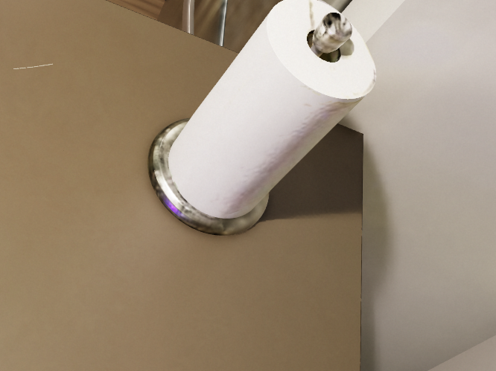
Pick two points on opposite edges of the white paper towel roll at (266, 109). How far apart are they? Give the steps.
Real size ≈ 13.6 cm
Opposite edges: (226, 69), (308, 151)
Size in the image = √((308 − 226)² + (151 − 69)²) = 116 px
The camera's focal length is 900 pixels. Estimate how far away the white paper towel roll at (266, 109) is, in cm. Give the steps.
Depth = focal length × real size ÷ size in the image = 900 × 13.6 ÷ 116 = 105.5 cm
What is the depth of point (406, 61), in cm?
125.3
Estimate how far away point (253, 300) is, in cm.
115.2
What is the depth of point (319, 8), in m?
1.015
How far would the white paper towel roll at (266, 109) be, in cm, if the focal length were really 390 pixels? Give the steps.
Depth = focal length × real size ÷ size in the image = 390 × 13.6 ÷ 116 = 45.7 cm
